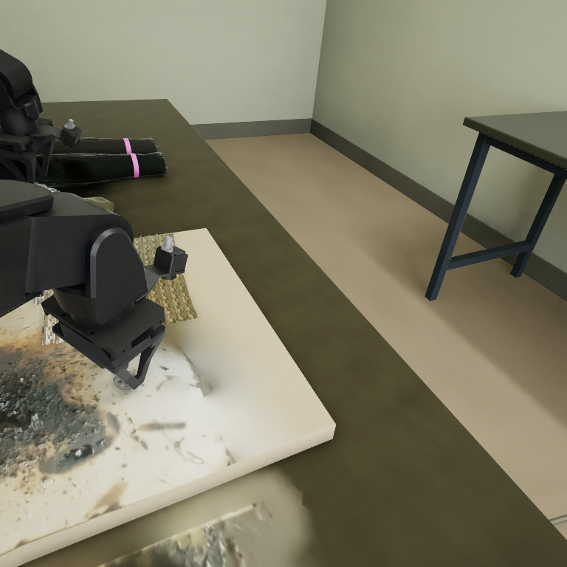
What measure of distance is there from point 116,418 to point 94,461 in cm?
4.9

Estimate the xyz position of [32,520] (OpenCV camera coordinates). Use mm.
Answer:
(-207, 195, 384)

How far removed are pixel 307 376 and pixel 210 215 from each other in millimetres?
438

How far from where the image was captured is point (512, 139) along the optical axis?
1554mm

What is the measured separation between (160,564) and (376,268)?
202.8 cm

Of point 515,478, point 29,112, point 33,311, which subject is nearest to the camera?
point 33,311

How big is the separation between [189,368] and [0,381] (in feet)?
0.647

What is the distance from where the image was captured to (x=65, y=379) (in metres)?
0.508

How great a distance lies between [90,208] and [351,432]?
35.1 centimetres

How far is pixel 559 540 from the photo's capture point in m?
0.437

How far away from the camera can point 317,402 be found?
51.3 cm

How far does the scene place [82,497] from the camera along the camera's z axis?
0.403 meters

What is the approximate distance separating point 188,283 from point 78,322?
258 mm

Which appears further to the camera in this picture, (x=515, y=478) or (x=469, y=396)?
(x=469, y=396)

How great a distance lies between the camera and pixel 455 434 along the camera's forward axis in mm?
526

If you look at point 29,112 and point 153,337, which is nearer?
point 153,337

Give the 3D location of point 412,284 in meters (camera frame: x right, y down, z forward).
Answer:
(0.613, 0.005, 2.222)

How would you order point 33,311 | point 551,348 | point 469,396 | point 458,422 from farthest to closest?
point 551,348 → point 469,396 → point 33,311 → point 458,422

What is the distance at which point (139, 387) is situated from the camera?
1.665 ft

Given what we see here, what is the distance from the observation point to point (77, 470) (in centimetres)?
42.3

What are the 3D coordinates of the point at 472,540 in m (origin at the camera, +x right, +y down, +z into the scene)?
(0.174, 0.236, 0.429)

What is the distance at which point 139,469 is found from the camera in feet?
1.408

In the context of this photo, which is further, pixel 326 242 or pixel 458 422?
pixel 326 242
